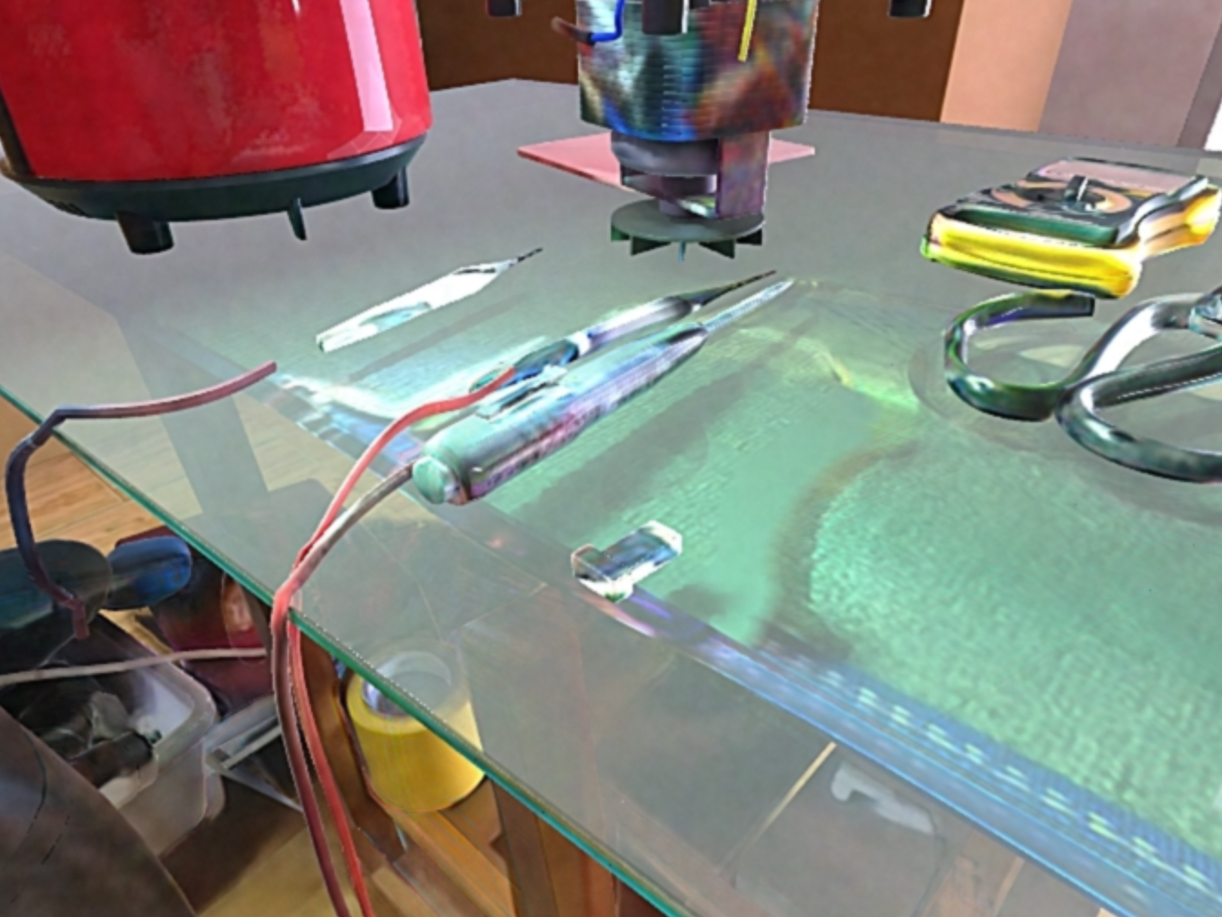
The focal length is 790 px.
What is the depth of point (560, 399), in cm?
19.0
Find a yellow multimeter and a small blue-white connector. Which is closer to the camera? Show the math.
Yellow multimeter: pixel (1077, 210), depth ≈ 29.0 cm
Small blue-white connector: pixel (655, 541), depth ≈ 16.1 cm
Depths: 16.1 < 29.0
Closer: small blue-white connector
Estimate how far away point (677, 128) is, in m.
0.28
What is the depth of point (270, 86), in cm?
31.0
